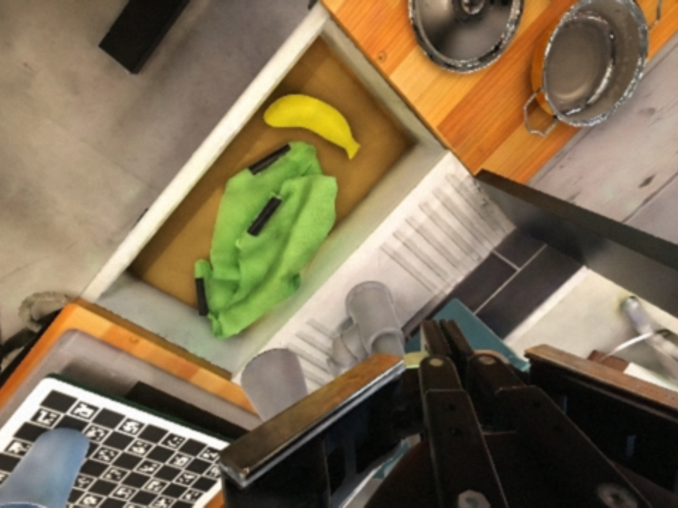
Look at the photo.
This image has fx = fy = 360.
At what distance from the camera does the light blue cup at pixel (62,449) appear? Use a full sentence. The depth of the light blue cup at pixel (62,449) is 30.9cm.
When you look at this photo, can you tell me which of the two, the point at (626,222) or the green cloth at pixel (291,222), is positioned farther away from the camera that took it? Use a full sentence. Ranking the point at (626,222) and the green cloth at pixel (291,222) by depth, the farther comes out as the green cloth at pixel (291,222).
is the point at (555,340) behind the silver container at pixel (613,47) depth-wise Yes
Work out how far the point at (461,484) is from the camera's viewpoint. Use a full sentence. Along the camera's viewing axis, the point at (461,484) is 6.5cm out.
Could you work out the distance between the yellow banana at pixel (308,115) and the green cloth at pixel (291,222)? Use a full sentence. The Euclidean distance from the yellow banana at pixel (308,115) to the green cloth at pixel (291,222) measures 11.0cm.
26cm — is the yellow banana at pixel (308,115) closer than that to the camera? No
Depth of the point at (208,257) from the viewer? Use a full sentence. The camera sees the point at (208,257) at a depth of 42.1cm.
